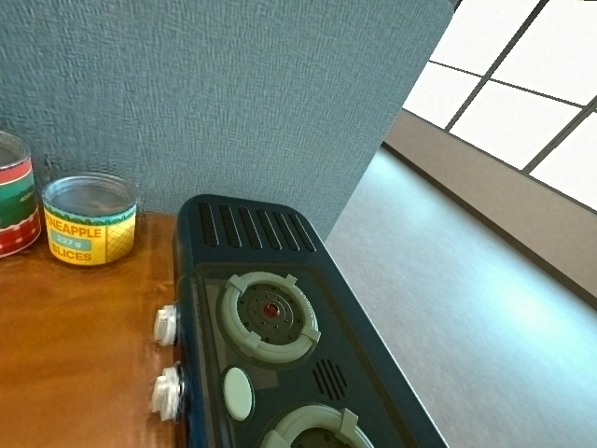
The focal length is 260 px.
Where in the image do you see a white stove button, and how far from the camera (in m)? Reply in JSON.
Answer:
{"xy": [235, 380], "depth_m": 0.163}

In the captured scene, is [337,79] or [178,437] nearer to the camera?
[178,437]

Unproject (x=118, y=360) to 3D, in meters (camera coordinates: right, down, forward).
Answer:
(-0.130, 0.098, 0.179)

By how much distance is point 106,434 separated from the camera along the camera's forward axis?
14.9cm

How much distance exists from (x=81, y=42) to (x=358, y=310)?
33.2 cm

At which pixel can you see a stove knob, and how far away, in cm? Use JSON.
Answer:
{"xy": [161, 399], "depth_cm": 15.7}

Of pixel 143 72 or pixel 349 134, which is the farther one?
pixel 349 134

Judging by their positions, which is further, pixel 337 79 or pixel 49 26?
pixel 337 79

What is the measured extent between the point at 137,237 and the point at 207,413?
0.643ft

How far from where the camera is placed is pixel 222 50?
0.233 metres

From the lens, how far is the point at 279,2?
0.226m

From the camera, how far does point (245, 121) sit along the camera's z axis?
0.282m

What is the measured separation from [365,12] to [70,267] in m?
0.357

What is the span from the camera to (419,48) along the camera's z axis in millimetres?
301

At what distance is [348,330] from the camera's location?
0.242m

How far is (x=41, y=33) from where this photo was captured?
0.183 meters

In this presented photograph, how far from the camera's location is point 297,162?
341mm

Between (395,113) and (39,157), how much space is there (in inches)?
15.44

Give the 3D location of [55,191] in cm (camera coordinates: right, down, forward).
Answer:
(-20.4, -2.7, 20.6)
